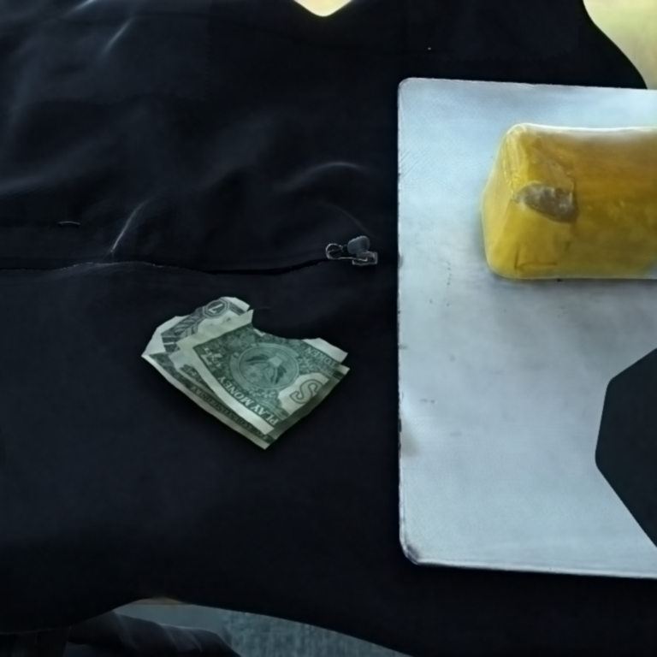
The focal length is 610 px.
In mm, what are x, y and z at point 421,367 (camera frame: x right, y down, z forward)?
(44, 19, 294)

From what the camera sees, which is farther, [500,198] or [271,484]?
[500,198]

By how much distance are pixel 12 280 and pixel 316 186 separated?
0.576ft

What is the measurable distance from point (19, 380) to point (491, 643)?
246 mm

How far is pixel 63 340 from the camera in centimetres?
31.1

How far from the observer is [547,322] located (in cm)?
30.7

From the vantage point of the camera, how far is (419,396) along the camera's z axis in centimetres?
28.6

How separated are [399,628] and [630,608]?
0.094 meters

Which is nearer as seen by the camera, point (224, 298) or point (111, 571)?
point (111, 571)

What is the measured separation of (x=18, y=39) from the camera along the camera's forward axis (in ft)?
1.363

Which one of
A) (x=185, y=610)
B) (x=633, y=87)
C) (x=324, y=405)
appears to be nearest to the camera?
(x=324, y=405)

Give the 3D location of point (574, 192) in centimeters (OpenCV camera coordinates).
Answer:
(11.0, -6.0, 27.4)

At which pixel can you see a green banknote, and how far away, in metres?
(297, 375), 0.294 metres

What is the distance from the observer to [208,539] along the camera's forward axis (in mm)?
246

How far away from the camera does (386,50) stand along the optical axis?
1.304ft

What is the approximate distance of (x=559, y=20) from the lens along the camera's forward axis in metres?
0.396

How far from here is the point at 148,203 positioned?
34.8cm

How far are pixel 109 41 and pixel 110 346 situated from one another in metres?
0.215
